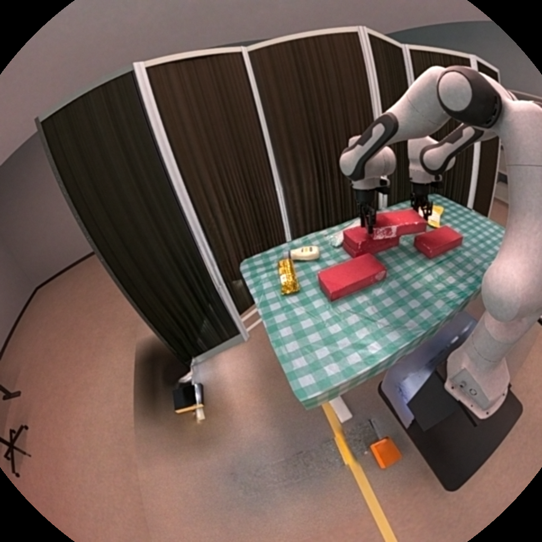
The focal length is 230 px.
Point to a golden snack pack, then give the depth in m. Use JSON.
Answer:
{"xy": [289, 282], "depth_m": 0.823}

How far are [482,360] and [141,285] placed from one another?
136.0 centimetres

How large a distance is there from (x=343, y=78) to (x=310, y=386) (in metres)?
1.279

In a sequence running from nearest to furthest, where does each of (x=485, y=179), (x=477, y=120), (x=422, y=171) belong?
(x=477, y=120) < (x=422, y=171) < (x=485, y=179)

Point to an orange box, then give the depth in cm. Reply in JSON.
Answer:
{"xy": [387, 448], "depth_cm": 76.4}

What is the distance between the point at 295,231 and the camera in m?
1.491

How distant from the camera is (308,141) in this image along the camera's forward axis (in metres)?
1.081

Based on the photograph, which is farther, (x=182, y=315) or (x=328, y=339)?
(x=182, y=315)

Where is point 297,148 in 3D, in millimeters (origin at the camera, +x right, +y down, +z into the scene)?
(142, -663, 1128)

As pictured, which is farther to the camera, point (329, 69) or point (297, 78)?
point (297, 78)

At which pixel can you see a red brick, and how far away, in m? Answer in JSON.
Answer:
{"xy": [431, 247], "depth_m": 0.774}

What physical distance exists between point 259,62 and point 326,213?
95.9 centimetres

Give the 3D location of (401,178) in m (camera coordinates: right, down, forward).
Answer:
(0.822, -0.585, 1.211)

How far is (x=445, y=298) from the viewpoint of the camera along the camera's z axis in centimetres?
62.5

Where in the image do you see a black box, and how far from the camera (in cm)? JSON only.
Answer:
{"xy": [191, 401], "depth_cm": 124.0}

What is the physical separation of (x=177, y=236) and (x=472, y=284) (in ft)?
4.221

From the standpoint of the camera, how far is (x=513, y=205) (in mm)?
207

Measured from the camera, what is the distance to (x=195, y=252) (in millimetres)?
1114

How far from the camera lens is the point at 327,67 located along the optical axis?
0.782 meters

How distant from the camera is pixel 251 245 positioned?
4.437 feet

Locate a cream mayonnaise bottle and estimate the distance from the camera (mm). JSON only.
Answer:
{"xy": [310, 254], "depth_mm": 936}

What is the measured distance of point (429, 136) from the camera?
3.614 feet
